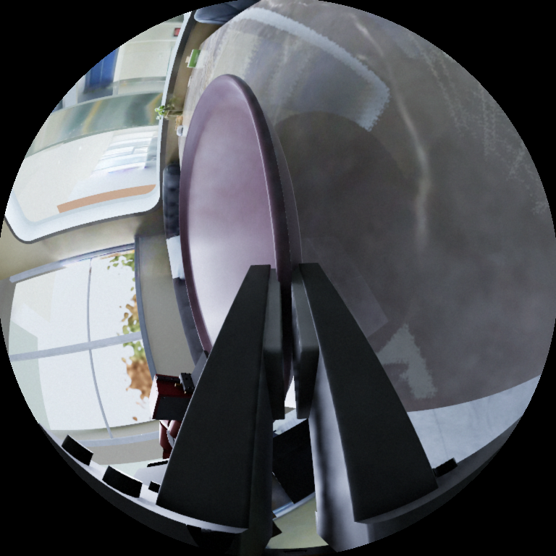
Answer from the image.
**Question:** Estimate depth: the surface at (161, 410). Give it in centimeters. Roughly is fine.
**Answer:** 23 cm

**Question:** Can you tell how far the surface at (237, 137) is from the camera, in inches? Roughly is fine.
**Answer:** 4 in

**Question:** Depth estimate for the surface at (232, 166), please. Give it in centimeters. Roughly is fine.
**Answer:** 11 cm

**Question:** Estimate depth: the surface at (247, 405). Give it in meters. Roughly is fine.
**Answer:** 0.02 m

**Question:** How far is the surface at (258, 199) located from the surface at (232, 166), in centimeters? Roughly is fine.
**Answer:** 5 cm

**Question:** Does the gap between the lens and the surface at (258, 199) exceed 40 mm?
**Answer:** Yes

